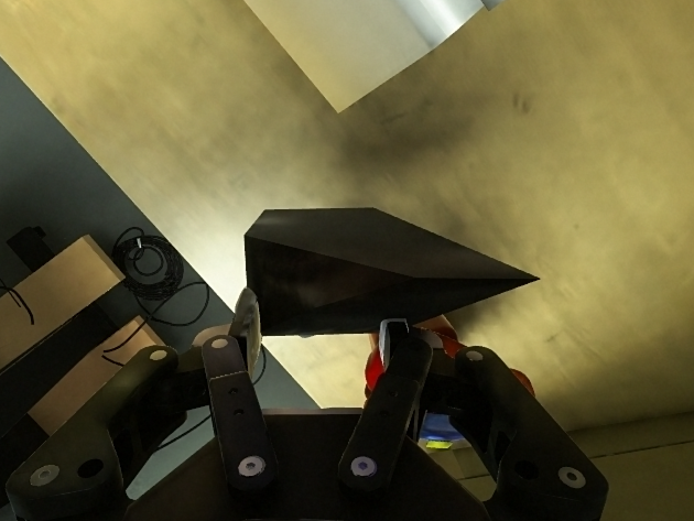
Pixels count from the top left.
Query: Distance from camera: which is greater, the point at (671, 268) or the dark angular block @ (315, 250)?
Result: point at (671, 268)
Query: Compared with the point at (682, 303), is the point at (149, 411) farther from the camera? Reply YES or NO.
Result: NO
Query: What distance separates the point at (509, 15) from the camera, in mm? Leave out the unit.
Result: 373
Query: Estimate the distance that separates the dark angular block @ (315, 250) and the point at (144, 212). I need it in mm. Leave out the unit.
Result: 266
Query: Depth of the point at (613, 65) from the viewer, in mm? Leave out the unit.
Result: 389
